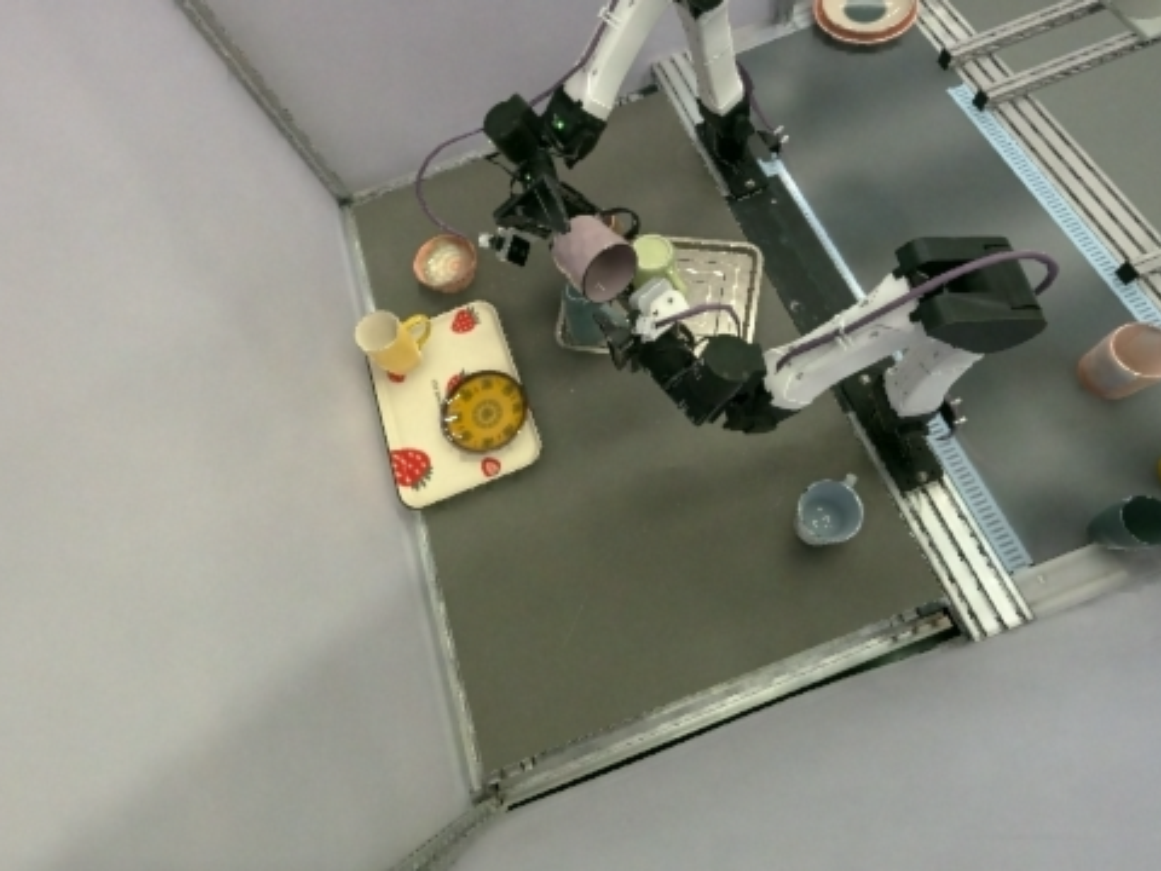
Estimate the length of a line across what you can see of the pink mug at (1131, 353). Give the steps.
Physical size: about 9.7 cm
Edge pixels: (1121, 326), (1145, 386)
Size in the image = sqrt((1145 - 1121)^2 + (386 - 326)^2) = 65 px
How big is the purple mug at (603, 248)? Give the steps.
Physical size: about 11.6 cm
Edge pixels: (569, 277), (639, 220)
Size in the image = sqrt((639 - 569)^2 + (277 - 220)^2) = 90 px
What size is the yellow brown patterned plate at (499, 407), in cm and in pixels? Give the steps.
Physical size: about 15.3 cm
Edge pixels: (440, 412), (526, 412)
Size in the image = 526 - 440 = 86 px
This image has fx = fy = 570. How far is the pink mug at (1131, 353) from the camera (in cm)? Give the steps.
Depth = focal length * physical size / size in the image = 570 * 9.7 / 65 = 85.1 cm
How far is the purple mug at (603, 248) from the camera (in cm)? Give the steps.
Depth = focal length * physical size / size in the image = 570 * 11.6 / 90 = 73.5 cm
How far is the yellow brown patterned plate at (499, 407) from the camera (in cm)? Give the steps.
Depth = focal length * physical size / size in the image = 570 * 15.3 / 86 = 101.4 cm
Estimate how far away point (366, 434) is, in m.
0.942
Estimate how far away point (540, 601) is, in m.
0.875
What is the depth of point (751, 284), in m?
1.013
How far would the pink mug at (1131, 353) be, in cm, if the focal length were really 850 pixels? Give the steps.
Depth = focal length * physical size / size in the image = 850 * 9.7 / 65 = 126.8 cm
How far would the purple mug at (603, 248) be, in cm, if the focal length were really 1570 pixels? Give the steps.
Depth = focal length * physical size / size in the image = 1570 * 11.6 / 90 = 202.4 cm
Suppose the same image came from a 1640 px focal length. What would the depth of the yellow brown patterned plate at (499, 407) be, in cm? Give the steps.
Depth = focal length * physical size / size in the image = 1640 * 15.3 / 86 = 291.8 cm
